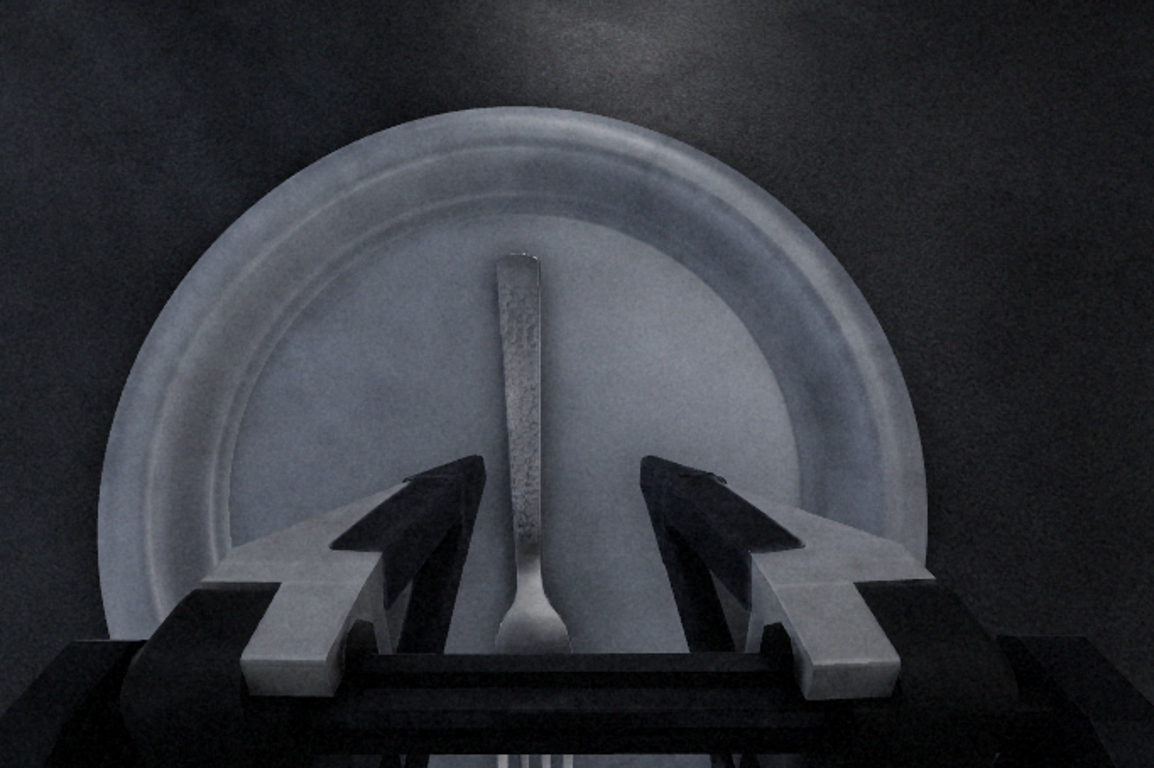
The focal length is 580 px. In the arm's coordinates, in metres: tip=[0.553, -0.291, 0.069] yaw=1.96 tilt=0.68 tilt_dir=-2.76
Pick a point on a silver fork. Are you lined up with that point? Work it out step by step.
Silver fork: at (519, 314)
Where the gripper would land, going straight down: (561, 476)
Offset right in the image ≈ -0.015 m
Offset up in the image ≈ 0.057 m
Image right, in the arm's axes = (cos(yaw), sin(yaw)) = (cos(1.96), sin(1.96)) = (-0.379, 0.925)
Image up, in the arm's axes = (-sin(yaw), cos(yaw)) = (-0.925, -0.379)
Move = offset right * image right + offset up * image up = -0.015 * (-0.379, 0.925) + 0.057 * (-0.925, -0.379) = (-0.047, -0.035) m
Target = tip + move = (0.553, -0.291) + (-0.047, -0.035) = (0.506, -0.326) m
Distance to move = sqrt((-0.047)^2 + (-0.035)^2) = 0.059 m
Lined up (within 0.02 m)? 0.059 >= 0.02, so no
